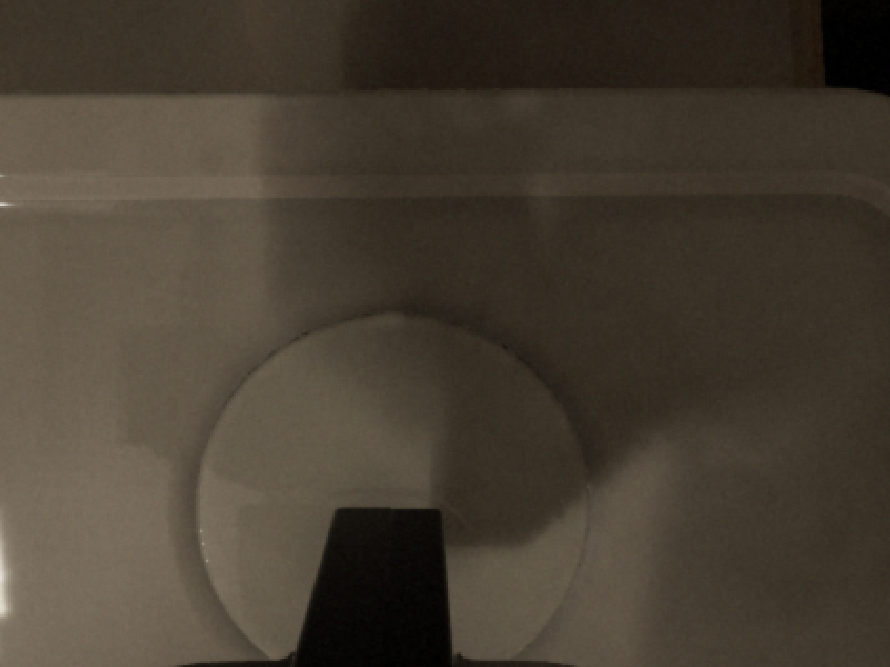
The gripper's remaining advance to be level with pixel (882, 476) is 2.4 cm.
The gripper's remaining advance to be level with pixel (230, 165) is 2.0 cm.
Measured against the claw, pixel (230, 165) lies left.
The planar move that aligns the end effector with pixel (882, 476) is 6.4 cm right and 0.8 cm up.
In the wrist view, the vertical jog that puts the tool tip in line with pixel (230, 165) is 4.8 cm up.
